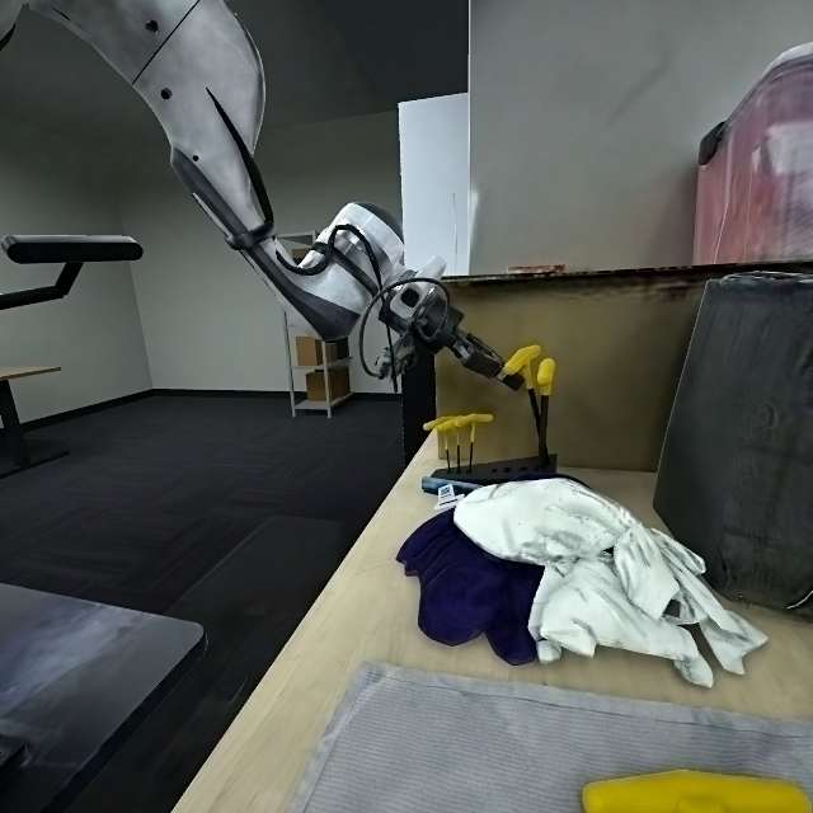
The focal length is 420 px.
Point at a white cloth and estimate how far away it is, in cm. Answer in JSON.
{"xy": [633, 616], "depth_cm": 34.0}
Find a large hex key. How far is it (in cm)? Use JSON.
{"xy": [511, 366], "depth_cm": 56.1}
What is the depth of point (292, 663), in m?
0.368
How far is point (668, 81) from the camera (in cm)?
109.4
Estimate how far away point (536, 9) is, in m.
1.122
